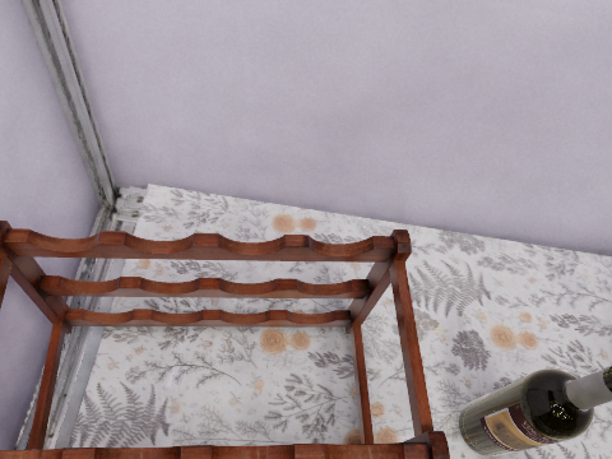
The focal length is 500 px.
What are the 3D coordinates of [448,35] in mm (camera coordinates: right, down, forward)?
(158, -217, 570)

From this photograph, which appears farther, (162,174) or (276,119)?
(162,174)

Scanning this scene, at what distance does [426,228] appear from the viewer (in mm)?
885

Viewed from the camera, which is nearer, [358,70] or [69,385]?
[358,70]

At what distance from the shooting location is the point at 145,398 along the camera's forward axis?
675 mm

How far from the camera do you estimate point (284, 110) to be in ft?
2.258

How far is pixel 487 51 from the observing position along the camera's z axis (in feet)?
1.924

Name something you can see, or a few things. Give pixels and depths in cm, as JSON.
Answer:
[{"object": "green wine bottle", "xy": [531, 423], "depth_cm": 56.3}, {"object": "brown wooden wine rack", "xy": [388, 269], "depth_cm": 57.1}]

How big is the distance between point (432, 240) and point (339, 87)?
350 mm

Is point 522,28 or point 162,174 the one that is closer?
point 522,28

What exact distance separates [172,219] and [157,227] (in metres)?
0.028

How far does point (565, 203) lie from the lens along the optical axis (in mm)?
828

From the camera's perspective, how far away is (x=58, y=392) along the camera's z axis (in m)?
0.677

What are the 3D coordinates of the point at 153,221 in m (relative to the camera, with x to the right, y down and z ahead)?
(-0.250, -0.014, 0.812)

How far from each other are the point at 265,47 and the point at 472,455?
23.87 inches

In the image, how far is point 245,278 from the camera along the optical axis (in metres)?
0.786

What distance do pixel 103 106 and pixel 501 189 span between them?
0.615 meters

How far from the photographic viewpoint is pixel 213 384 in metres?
0.698
